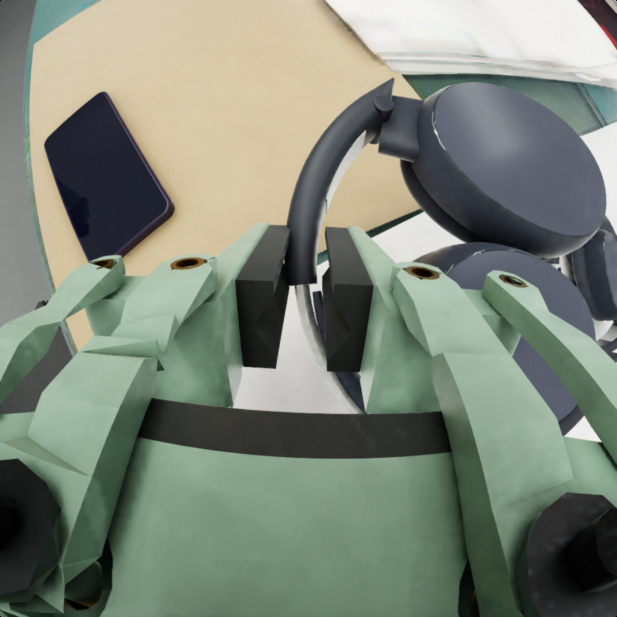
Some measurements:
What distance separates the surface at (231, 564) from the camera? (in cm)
Roughly 1.4 centimeters from the viewpoint.
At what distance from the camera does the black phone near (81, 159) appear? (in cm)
Roughly 17.8 centimeters from the viewpoint.
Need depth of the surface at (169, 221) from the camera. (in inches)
Maybe 7.7 inches.
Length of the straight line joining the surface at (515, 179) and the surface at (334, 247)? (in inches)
My estimate is 3.0 inches.
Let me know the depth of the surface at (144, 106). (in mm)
The depth is 192 millimeters.
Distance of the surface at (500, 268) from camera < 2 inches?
no
